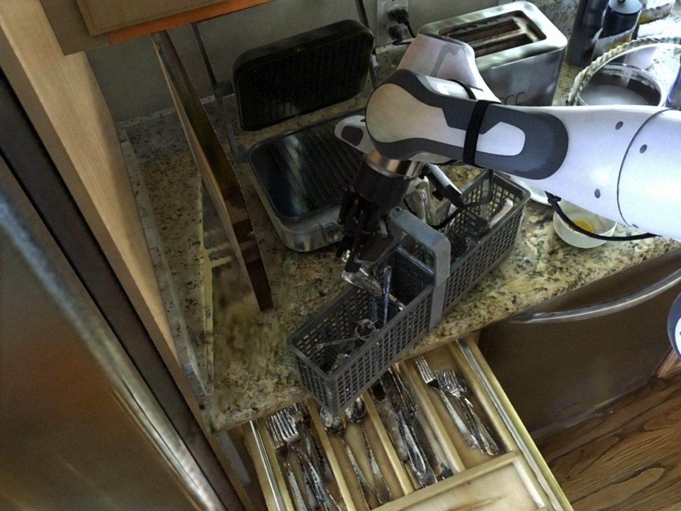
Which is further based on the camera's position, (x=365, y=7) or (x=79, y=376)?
(x=365, y=7)

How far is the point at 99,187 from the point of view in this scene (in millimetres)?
784

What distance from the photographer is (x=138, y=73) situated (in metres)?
1.290

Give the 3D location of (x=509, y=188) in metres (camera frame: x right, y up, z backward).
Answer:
(0.293, 0.116, -1.147)

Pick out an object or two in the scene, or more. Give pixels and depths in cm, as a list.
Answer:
- silver spoon (384, 495): 107.9 cm
- open contact grill (277, 92): 125.1 cm
- dark brown board (171, 65): 109.9 cm
- silver utensil (351, 279): 101.7 cm

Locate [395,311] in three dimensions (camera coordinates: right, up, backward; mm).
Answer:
(88, -89, -1059)

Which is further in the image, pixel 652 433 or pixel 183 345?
pixel 652 433

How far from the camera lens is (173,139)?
1412 millimetres

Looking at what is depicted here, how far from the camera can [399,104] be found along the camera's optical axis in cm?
71.6

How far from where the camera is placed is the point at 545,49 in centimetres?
127.8

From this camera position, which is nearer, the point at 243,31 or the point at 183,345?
the point at 183,345

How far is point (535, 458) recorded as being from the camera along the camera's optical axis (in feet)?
3.546

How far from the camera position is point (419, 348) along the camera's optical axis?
3.708ft

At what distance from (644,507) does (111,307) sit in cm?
166.1

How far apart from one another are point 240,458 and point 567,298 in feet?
2.347

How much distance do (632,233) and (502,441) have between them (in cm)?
46.2

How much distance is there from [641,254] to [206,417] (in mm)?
822

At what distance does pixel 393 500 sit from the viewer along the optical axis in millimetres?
1077
